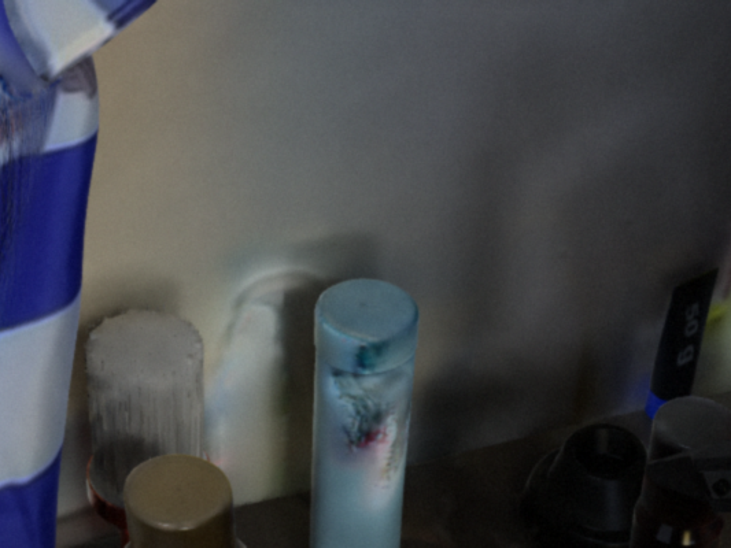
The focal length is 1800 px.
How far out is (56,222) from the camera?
0.46 meters

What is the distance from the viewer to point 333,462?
780 millimetres

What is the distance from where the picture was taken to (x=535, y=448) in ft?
3.05

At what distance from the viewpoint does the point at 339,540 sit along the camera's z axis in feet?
2.65

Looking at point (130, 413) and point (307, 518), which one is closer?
point (130, 413)

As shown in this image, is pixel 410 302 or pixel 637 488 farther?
pixel 637 488

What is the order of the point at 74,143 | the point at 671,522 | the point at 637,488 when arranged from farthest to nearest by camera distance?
1. the point at 637,488
2. the point at 671,522
3. the point at 74,143

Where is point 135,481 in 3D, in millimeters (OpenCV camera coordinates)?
(-82, 74, 645)

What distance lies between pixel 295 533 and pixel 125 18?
0.47 metres

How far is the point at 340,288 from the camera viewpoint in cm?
76.9

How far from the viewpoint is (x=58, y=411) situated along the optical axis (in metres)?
0.47

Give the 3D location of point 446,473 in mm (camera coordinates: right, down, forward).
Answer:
(41, 101, 912)

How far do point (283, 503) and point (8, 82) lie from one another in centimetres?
46.5

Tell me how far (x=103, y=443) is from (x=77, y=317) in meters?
0.29

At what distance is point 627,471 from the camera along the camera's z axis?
2.835ft

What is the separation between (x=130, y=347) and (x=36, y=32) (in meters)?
0.31

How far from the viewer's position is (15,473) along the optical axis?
0.46 metres
